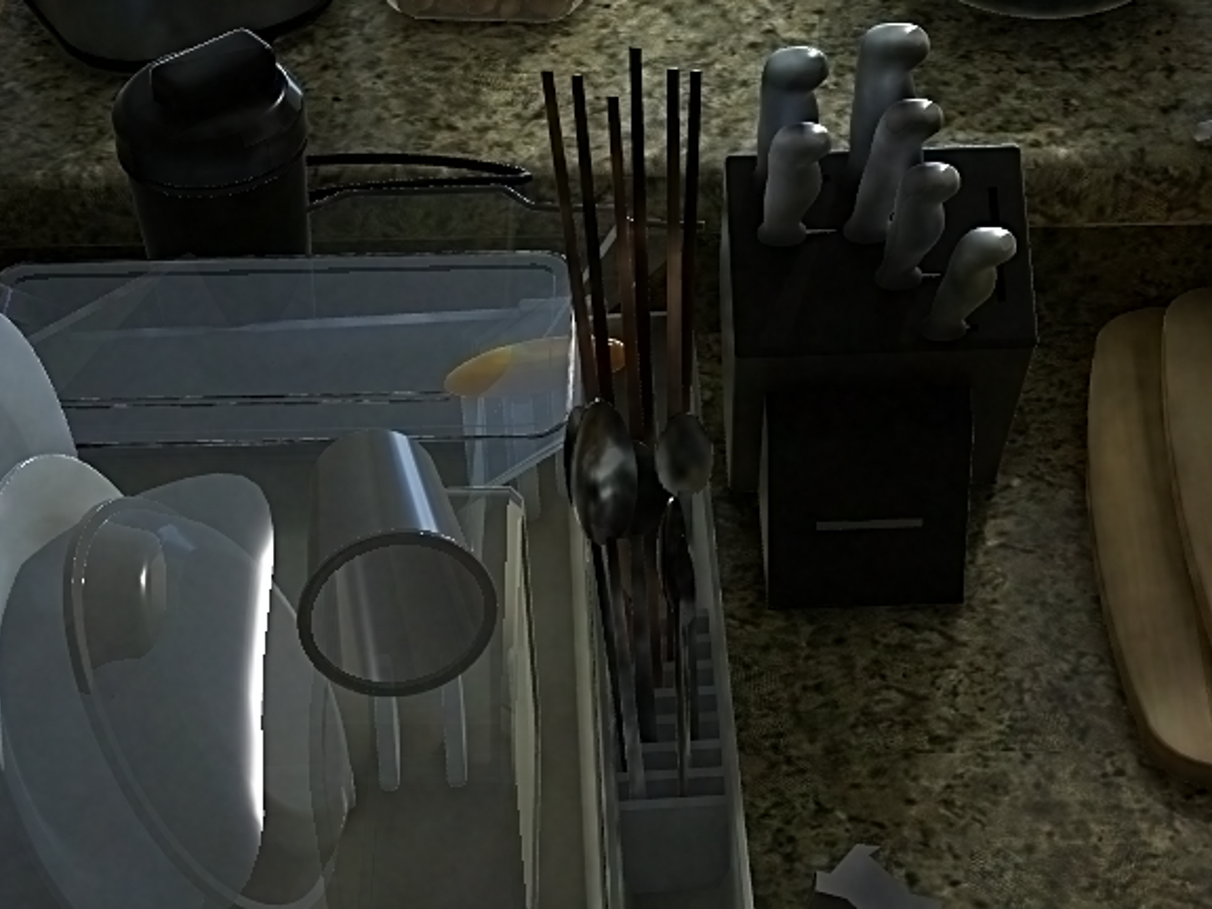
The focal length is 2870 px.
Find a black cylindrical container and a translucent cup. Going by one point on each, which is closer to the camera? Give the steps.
Black cylindrical container: pixel (249, 133), depth ≈ 135.4 cm
Translucent cup: pixel (405, 554), depth ≈ 115.0 cm
Compare the depths: 115.0 < 135.4
Closer to the camera: translucent cup
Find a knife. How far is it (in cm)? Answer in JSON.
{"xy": [876, 205], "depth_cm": 125.2}
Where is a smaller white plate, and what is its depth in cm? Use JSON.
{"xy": [55, 480], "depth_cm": 116.6}
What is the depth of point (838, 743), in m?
1.319
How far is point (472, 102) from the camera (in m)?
1.529
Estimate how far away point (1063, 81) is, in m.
1.530
